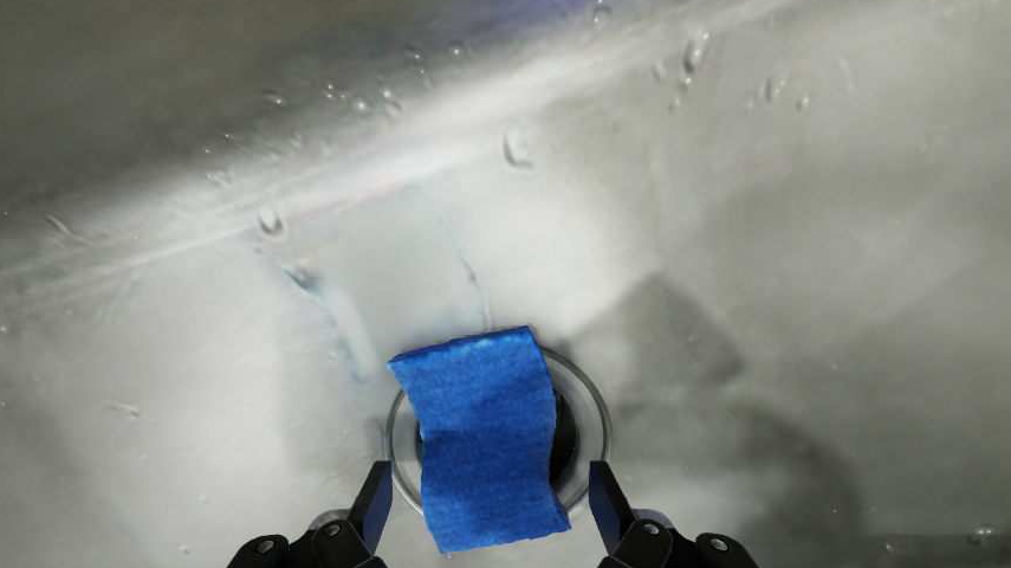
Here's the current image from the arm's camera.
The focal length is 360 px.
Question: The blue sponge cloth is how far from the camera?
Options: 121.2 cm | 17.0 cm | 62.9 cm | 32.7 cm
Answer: 17.0 cm

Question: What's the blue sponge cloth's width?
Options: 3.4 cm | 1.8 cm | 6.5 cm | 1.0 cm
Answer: 6.5 cm

